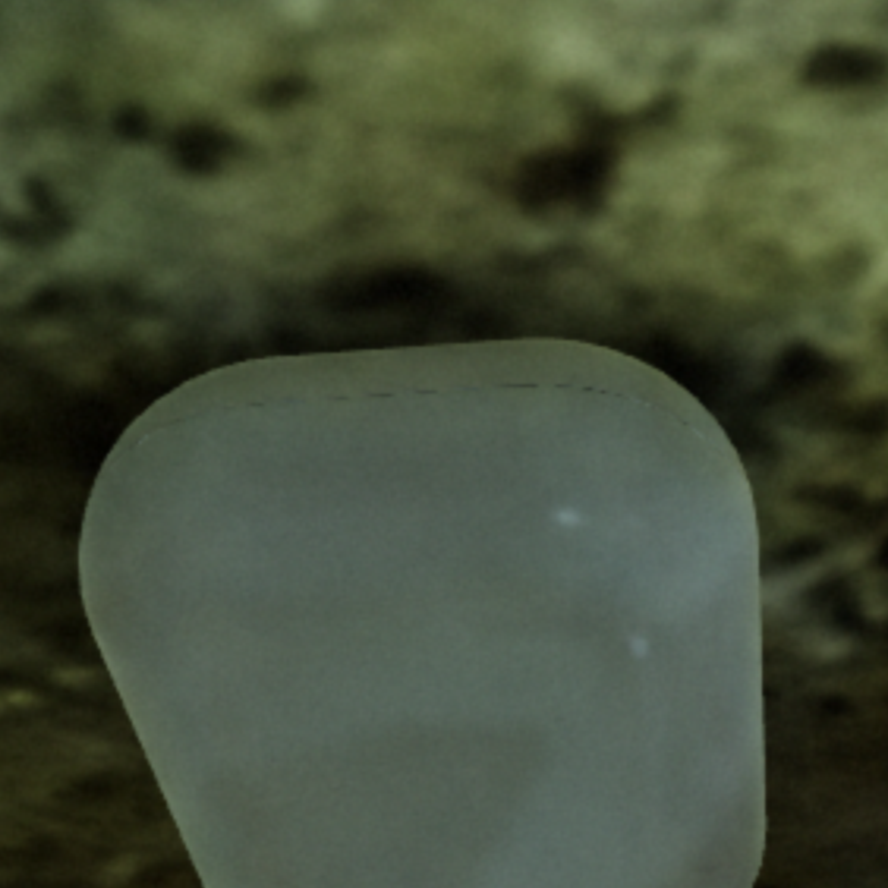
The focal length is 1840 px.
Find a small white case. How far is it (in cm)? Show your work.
Location: (294, 552)
Edges: (119, 690), (761, 650)
Size in the image = sqrt((761 - 119)**2 + (690 - 650)**2) = 643 px
Physical size ~ 4.1 cm
Distance = focal length * physical size / size in the image = 1840 * 4.1 / 643 = 11.7 cm
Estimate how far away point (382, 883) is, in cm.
13.2
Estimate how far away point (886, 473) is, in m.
0.13
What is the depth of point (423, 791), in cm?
12.4
